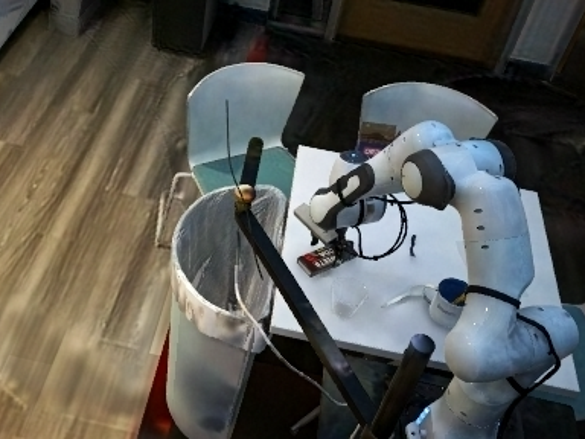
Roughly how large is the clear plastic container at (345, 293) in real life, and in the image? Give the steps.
True span: about 10.0 cm
Edges: (349, 277), (349, 316)
Span in the image = 316 - 277 = 39 px
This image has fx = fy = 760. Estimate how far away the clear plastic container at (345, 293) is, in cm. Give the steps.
Depth = focal length * true span / span in the image = 760 * 10.0 / 39 = 194.9 cm
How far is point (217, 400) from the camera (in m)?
2.213
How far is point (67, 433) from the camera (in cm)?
240.5
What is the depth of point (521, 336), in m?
1.311
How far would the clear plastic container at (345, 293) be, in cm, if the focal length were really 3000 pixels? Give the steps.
Depth = focal length * true span / span in the image = 3000 * 10.0 / 39 = 769.2 cm
